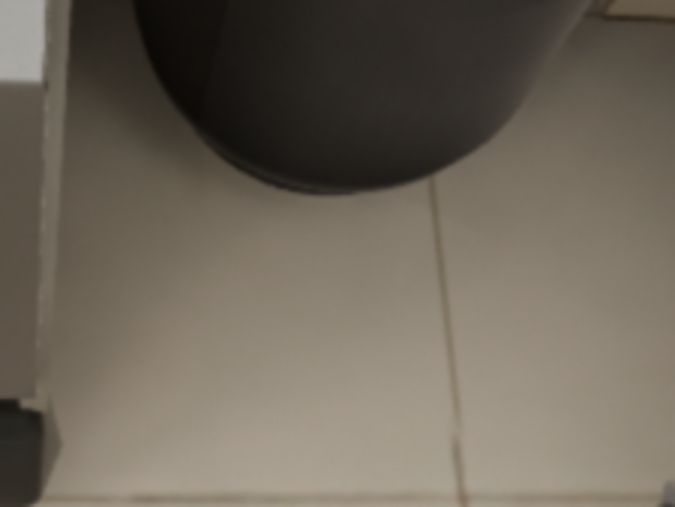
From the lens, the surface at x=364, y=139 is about 103.1 centimeters away.
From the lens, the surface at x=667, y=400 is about 120.7 centimeters away.
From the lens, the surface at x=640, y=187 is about 128.6 centimeters away.
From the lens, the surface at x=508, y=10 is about 89.2 centimeters away.
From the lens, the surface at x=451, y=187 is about 124.4 centimeters away.
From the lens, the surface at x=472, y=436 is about 115.5 centimeters away.
